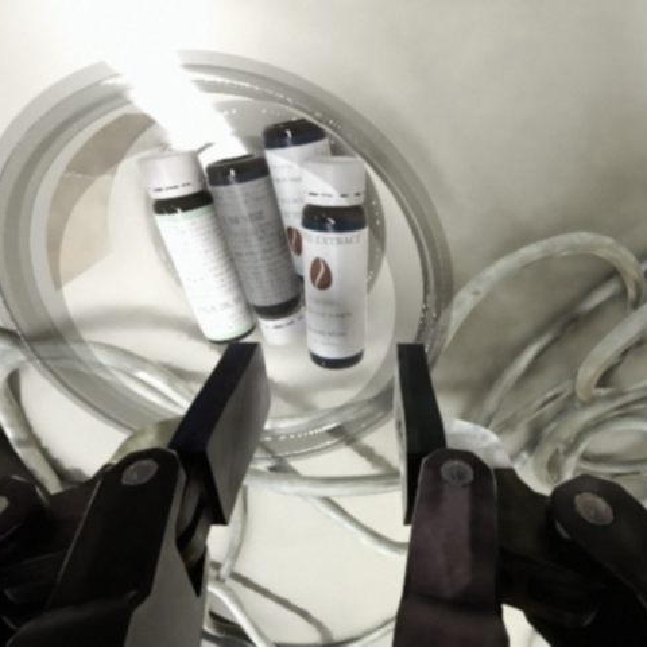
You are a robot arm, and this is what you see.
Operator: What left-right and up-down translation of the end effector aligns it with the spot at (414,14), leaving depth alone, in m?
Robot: right by 0.026, up by 0.090
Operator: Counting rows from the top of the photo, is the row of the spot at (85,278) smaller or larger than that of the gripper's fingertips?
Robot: smaller
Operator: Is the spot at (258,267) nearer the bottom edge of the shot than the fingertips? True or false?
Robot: false
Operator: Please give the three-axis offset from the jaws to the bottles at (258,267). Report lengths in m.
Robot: left by 0.035, up by 0.005, forward by 0.063
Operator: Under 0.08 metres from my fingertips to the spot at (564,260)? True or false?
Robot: false
